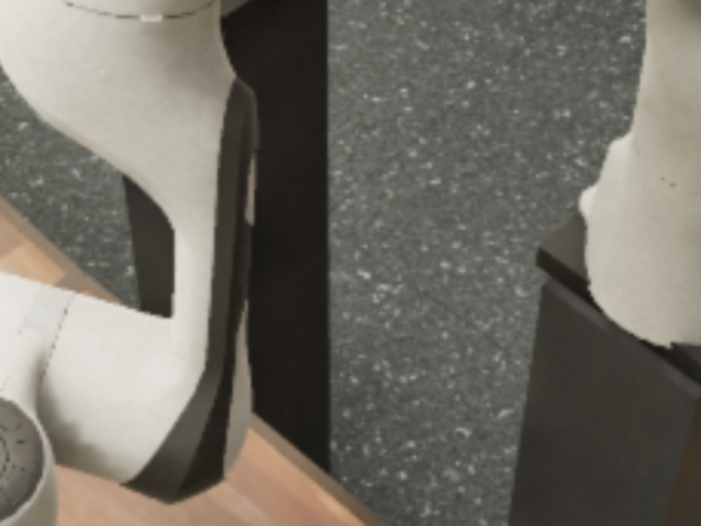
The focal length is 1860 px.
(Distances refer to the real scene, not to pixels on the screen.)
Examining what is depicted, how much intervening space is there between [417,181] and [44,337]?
1521 mm

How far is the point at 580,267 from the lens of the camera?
4.335 ft

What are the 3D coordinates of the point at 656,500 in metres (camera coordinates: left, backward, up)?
(-0.228, -1.395, -0.177)

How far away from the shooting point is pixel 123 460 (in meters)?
1.002

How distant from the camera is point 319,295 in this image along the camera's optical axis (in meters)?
1.912

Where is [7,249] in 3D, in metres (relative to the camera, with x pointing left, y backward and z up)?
(0.282, -1.516, 0.011)

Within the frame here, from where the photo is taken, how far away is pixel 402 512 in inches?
85.36

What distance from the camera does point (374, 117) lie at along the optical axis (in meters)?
2.560

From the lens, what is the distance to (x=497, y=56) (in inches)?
103.68

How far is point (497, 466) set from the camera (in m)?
2.209

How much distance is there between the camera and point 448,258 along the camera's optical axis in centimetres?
240.6

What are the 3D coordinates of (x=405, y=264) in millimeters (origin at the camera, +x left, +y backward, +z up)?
(-70, -2400, -2)

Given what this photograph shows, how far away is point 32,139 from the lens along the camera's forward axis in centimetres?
253.3
